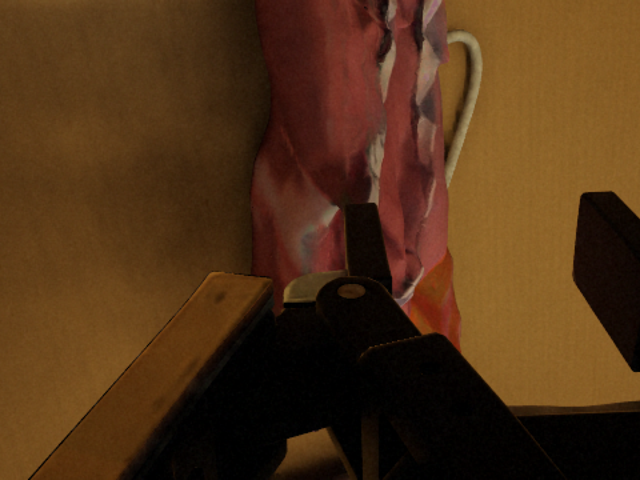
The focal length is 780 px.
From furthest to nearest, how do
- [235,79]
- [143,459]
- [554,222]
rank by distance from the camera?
1. [554,222]
2. [235,79]
3. [143,459]

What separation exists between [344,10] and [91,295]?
0.138 metres

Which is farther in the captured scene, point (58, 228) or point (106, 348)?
point (106, 348)

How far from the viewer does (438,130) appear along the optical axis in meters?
0.273

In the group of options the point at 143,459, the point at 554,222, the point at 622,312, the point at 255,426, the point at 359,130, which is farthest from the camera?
the point at 554,222

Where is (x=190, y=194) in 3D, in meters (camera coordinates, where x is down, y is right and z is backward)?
(-0.017, -0.049, -0.292)

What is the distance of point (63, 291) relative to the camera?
27.8cm

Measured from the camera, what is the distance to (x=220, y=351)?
0.106m

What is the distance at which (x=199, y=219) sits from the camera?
29.8cm

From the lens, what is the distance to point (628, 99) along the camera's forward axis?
16.42 inches

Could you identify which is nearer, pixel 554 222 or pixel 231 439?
pixel 231 439

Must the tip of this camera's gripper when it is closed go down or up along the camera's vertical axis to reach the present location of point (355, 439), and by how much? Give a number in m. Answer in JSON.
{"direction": "down", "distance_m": 0.034}

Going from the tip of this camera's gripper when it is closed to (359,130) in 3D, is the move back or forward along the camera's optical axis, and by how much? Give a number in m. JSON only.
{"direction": "forward", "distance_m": 0.050}

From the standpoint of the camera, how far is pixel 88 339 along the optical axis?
11.41 inches

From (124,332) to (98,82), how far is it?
9.5 cm

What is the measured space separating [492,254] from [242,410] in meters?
0.297

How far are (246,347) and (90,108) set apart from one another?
174 millimetres

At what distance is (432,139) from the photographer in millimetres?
265

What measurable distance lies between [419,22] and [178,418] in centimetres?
19.5

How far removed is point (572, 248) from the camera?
435 mm

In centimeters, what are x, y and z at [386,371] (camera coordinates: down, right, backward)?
(1.7, 0.8, -9.8)

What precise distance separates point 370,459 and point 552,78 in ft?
1.018

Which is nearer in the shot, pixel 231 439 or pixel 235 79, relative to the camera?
pixel 231 439

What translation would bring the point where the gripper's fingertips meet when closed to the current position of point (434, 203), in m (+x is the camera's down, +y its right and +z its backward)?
(-0.011, 0.004, -0.090)

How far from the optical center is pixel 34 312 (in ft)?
0.902

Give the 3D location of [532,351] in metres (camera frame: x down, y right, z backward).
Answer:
(0.065, 0.124, -0.447)

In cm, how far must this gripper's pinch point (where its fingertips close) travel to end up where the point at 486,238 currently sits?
22.5
